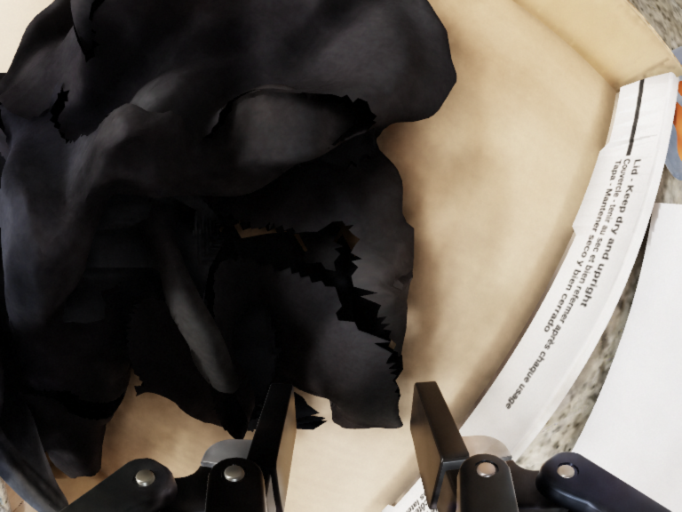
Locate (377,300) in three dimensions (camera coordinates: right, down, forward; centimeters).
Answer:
(1.1, 1.3, 9.6)

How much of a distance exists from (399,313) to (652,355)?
0.424 feet

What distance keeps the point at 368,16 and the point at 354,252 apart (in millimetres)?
71

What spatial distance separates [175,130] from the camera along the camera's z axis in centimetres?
6.2

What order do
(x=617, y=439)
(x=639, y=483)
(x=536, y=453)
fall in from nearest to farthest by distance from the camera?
1. (x=639, y=483)
2. (x=617, y=439)
3. (x=536, y=453)

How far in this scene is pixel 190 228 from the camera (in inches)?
3.63

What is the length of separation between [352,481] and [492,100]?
170mm

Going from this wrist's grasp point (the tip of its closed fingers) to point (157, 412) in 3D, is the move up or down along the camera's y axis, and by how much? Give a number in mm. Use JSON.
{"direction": "down", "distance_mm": 20}

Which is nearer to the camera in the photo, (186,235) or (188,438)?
(186,235)

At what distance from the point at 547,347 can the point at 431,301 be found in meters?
0.048

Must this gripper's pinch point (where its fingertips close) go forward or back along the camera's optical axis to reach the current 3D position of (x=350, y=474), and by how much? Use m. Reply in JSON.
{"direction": "forward", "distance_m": 0.024}

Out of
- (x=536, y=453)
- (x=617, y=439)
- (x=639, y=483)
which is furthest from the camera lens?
(x=536, y=453)

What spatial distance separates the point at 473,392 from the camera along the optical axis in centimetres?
12.4

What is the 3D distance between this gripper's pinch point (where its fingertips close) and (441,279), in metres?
0.053

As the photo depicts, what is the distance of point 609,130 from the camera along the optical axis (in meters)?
0.109

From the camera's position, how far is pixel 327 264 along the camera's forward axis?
10.7cm

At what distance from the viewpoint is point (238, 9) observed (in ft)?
0.249

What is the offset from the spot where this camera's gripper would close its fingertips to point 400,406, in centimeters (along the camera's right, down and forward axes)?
(2.0, 1.0, 1.9)

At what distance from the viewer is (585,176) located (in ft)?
0.368

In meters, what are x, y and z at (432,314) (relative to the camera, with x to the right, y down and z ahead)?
(0.033, 0.021, 0.117)

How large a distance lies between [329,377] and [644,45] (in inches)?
7.08

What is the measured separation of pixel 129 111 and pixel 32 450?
0.411ft

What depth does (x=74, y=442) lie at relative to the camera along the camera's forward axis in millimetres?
98

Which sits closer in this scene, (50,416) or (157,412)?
(50,416)

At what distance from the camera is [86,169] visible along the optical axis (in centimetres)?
5.9

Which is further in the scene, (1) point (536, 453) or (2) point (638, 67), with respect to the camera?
(1) point (536, 453)

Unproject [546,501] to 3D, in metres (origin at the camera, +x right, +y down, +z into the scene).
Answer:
(0.043, 0.052, 0.047)
